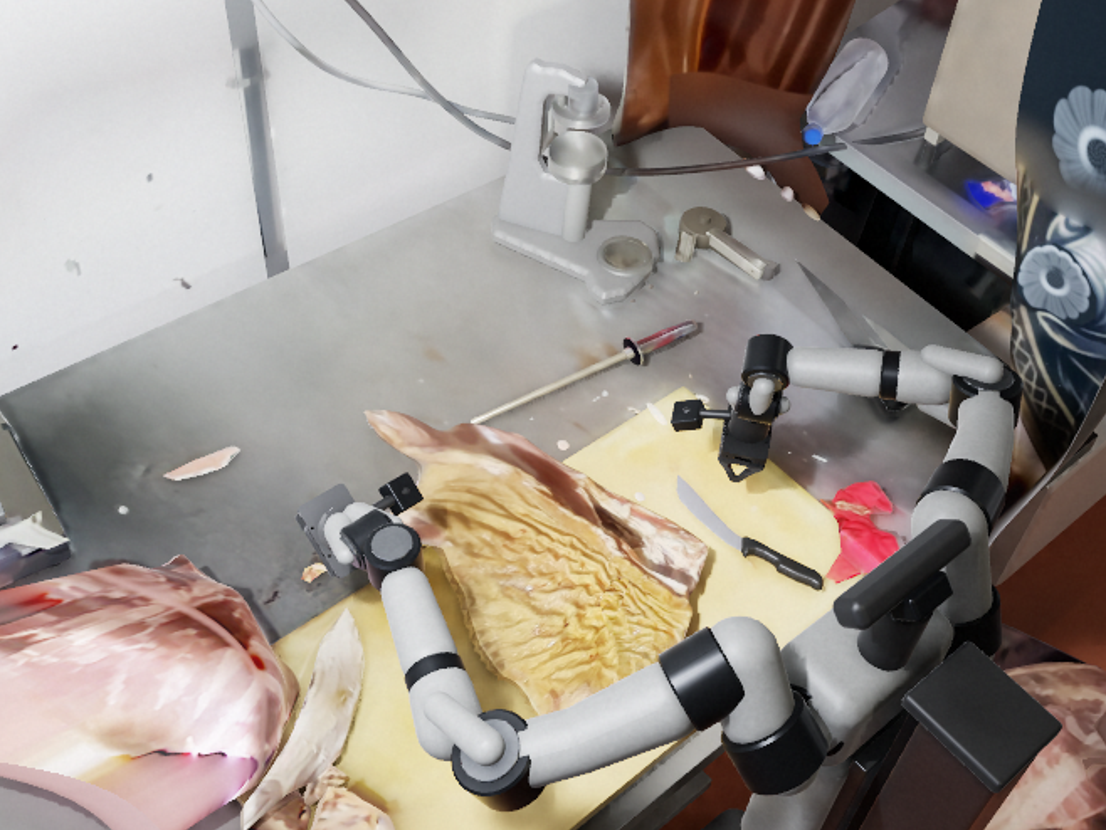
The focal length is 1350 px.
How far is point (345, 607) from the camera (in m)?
1.810
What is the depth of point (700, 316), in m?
2.336
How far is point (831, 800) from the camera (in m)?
1.529
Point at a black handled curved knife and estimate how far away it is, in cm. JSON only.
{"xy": [790, 572], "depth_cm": 193.7}
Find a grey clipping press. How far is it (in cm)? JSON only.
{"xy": [563, 189], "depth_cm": 230.3}
